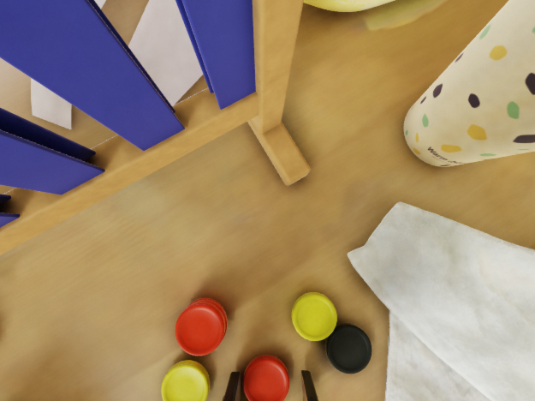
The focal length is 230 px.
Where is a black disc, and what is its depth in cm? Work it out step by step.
Location: (345, 339)
Endpoints: (325, 348), (371, 348)
Size in the image = 371 - 325 = 46 px
Actual size ~ 3.2 cm
Depth = focal length * actual size / size in the image = 230 * 3.2 / 46 = 16.0 cm
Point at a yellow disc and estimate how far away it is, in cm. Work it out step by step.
Location: (187, 392)
Endpoints: (164, 377), (207, 398)
Size in the image = sqrt((207 - 164)**2 + (398 - 377)**2) = 48 px
Actual size ~ 3.2 cm
Depth = focal length * actual size / size in the image = 230 * 3.2 / 48 = 15.3 cm
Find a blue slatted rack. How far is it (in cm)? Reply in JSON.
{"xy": [222, 14], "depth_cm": 7.1}
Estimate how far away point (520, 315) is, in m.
0.145
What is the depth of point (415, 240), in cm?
14.8
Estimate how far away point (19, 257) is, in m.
0.168
